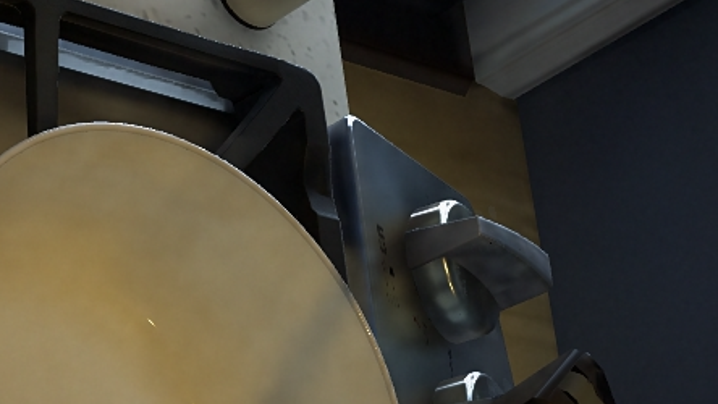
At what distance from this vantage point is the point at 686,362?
2514 millimetres

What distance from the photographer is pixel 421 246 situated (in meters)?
1.090

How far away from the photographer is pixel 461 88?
2.672 meters

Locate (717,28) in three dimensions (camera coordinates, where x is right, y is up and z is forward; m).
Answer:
(0.305, 0.148, 2.562)

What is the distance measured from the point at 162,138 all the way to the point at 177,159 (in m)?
0.012

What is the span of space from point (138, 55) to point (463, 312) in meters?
0.156

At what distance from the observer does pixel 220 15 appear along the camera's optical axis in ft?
3.641

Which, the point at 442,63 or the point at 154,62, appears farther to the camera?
the point at 442,63

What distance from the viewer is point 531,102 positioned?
8.905ft

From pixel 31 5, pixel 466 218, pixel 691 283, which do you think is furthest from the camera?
pixel 691 283

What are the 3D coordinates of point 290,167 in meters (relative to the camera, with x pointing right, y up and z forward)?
(-0.024, 0.012, 1.051)

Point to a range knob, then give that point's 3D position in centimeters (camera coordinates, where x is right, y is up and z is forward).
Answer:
(455, 239), at (3.5, -1.4, 108.3)

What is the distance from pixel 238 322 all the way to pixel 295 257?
0.033m

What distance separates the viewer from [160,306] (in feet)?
3.110

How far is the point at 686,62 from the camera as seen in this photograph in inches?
101.62

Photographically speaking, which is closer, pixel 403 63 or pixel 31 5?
pixel 31 5

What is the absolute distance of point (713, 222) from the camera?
2.522 metres

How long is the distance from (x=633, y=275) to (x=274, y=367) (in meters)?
1.654
